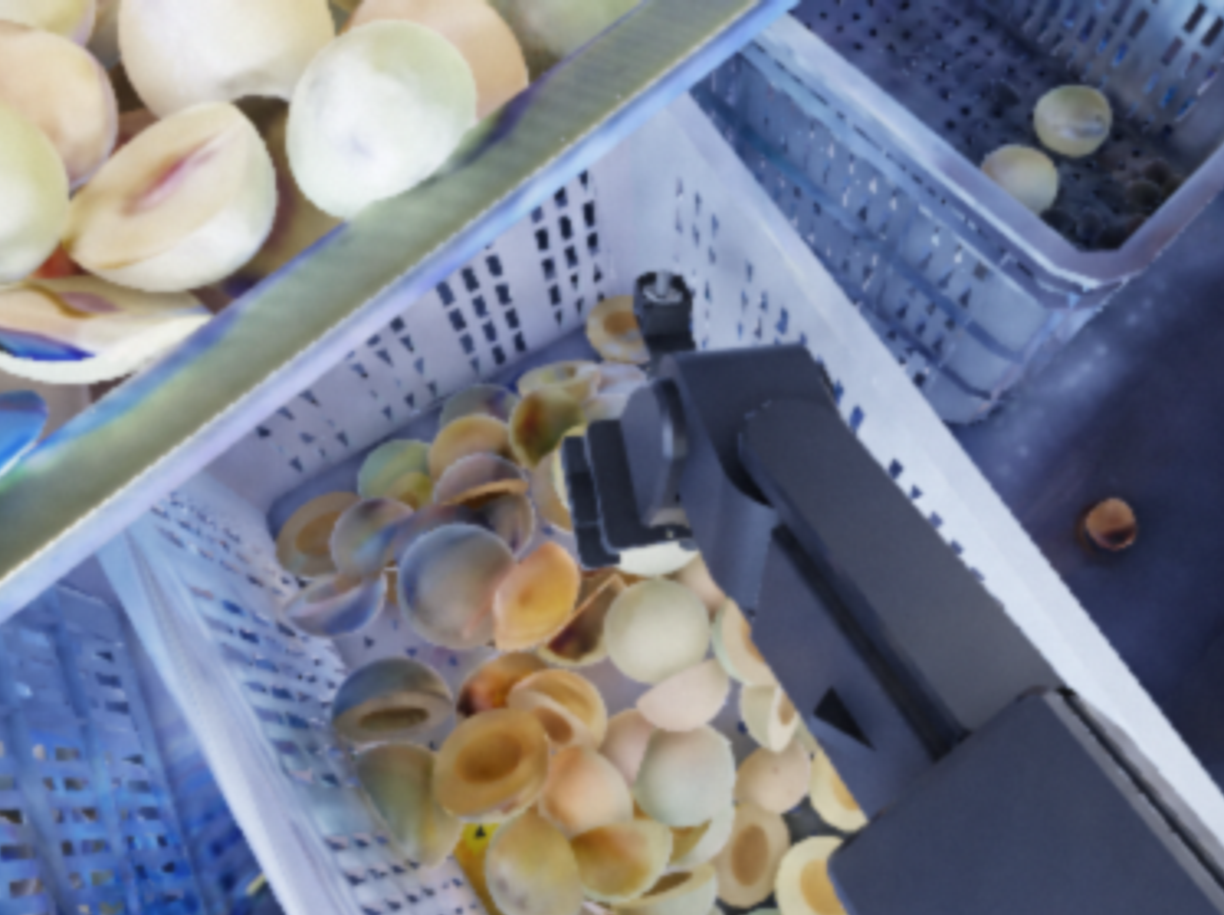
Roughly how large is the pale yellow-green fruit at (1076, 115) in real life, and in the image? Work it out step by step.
Actual span ≈ 5.8 cm
Edges: (1047, 145), (1099, 93)
Apparent span = √((1099 − 1047)² + (145 − 93)²) = 74 px
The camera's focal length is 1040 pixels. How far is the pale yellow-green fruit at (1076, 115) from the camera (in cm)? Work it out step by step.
Depth = focal length × actual span ÷ apparent span = 1040 × 5.8 ÷ 74 = 81.5 cm
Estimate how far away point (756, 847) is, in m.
0.671
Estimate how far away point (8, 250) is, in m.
0.301
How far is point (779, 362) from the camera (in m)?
0.427
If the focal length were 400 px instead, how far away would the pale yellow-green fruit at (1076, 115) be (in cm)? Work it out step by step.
Depth = focal length × actual span ÷ apparent span = 400 × 5.8 ÷ 74 = 31.4 cm
